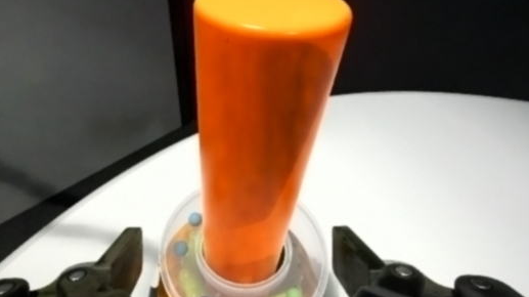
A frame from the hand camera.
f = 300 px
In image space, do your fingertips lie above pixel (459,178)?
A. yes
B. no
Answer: B
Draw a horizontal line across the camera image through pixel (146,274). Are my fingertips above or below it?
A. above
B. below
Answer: A
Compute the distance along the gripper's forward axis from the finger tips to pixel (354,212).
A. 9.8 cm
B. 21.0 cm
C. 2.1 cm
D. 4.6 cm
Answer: A
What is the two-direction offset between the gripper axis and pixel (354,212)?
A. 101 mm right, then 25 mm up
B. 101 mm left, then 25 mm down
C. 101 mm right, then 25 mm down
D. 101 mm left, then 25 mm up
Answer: C
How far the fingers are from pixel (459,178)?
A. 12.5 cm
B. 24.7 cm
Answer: B
